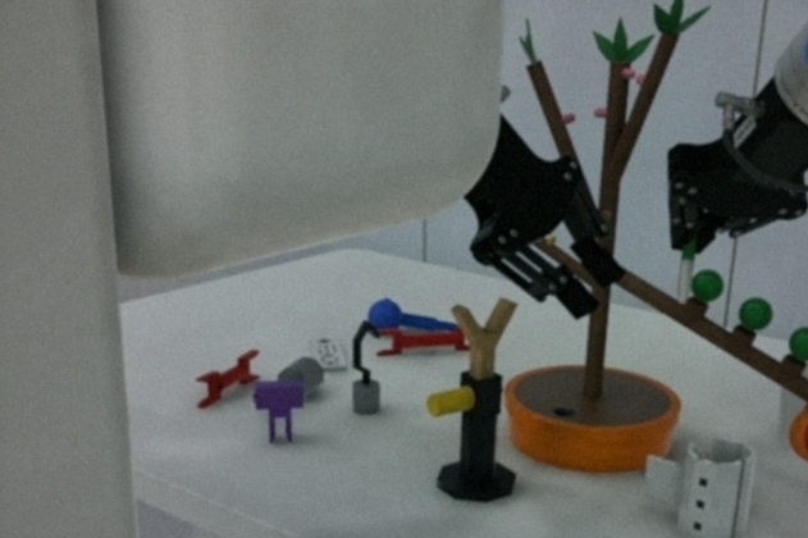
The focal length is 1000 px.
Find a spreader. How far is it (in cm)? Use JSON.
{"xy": [227, 379], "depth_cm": 80.4}
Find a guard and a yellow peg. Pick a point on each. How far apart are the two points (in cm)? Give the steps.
Guard: at (719, 500), depth ≈ 60.6 cm
Yellow peg: at (460, 399), depth ≈ 64.3 cm
Difference in the image plane ≈ 16.8 cm
Depth difference = 64.3 - 60.6 = 3.7 cm
Straight-line distance = sqrt(difference in the image plane^2 + depth difference^2) = sqrt(16.8^2 + 3.7^2) = 17.2 cm
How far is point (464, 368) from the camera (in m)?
0.901
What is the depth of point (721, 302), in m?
1.053
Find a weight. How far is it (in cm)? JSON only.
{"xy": [369, 406], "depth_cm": 78.6}
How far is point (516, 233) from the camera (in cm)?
55.9
